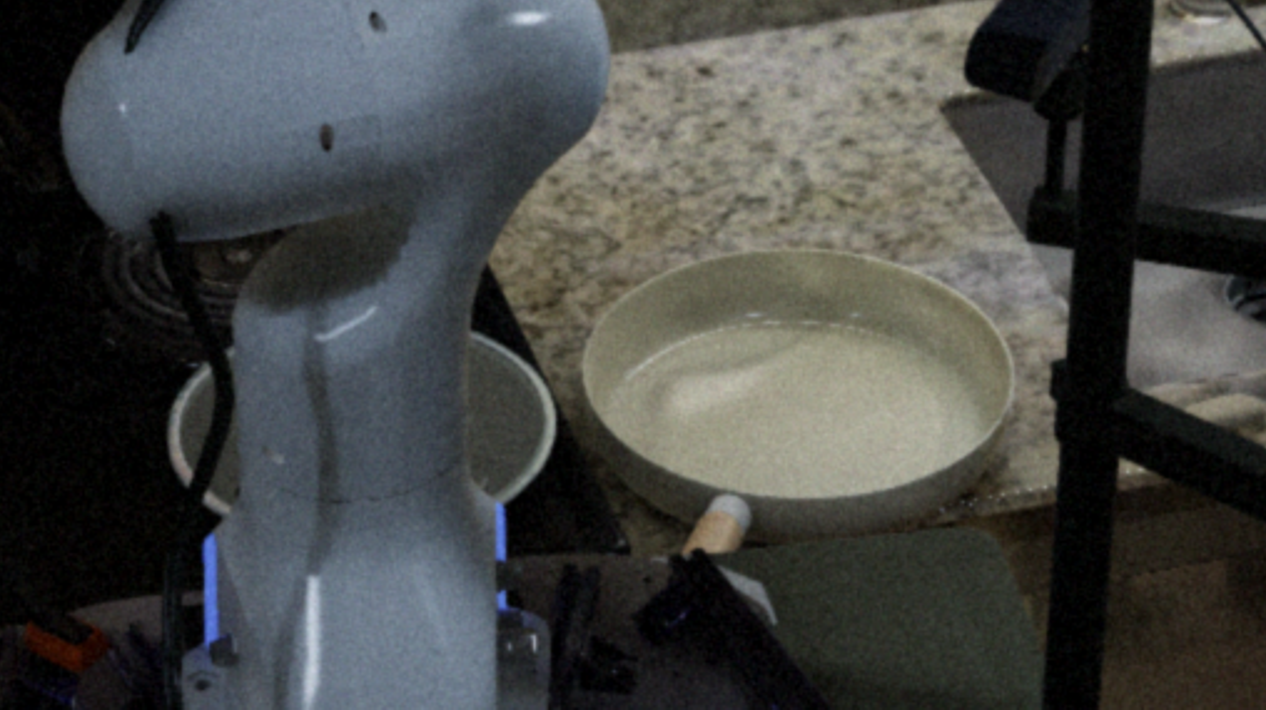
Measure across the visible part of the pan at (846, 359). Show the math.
Physical span: about 28.6 cm
Edges: (588, 416), (1014, 372)
Span in the image = sqrt((1014 - 588)^2 + (416 - 372)^2) = 428 px
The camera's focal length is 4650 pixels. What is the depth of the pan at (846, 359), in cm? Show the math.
Distance = focal length * physical span / span in the image = 4650 * 28.6 / 428 = 310.7 cm
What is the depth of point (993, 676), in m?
2.403
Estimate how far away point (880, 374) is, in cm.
315.9
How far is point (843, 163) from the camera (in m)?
3.392
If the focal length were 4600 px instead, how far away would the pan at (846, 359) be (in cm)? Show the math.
Distance = focal length * physical span / span in the image = 4600 * 28.6 / 428 = 307.4 cm
